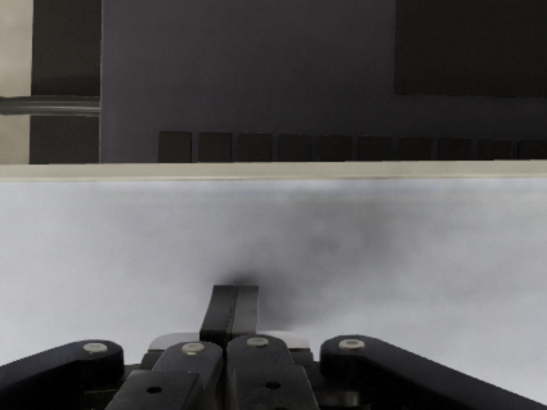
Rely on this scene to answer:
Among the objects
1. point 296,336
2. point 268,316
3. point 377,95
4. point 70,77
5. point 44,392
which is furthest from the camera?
point 70,77

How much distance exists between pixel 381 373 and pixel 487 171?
2.24 inches

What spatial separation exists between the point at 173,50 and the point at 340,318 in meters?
0.183

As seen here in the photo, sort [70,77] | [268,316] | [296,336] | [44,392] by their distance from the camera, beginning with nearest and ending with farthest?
[44,392] < [296,336] < [268,316] < [70,77]

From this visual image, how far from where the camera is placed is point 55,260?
18.0 centimetres

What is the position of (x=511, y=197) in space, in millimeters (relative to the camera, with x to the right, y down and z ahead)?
(55, -2, 165)

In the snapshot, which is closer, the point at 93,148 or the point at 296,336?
the point at 296,336

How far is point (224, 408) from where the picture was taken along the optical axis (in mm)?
148

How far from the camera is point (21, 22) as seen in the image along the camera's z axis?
128.9 centimetres

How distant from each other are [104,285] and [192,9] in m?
0.184

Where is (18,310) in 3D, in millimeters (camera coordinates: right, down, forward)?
(-70, 29, 195)

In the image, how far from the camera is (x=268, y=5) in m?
0.332

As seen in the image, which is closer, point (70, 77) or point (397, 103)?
point (397, 103)

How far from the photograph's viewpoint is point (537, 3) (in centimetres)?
33.2

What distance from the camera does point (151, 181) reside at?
16.1 cm

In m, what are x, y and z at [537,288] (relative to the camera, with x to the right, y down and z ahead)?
(0.070, 0.022, 0.190)

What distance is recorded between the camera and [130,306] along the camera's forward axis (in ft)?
0.638

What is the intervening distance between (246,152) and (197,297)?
0.499ft

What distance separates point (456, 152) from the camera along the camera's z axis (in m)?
0.335

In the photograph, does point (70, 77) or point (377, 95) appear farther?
point (70, 77)

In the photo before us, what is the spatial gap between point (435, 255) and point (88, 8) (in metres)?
0.346

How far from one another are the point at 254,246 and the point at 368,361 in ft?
0.174

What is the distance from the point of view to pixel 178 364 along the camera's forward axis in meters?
0.140
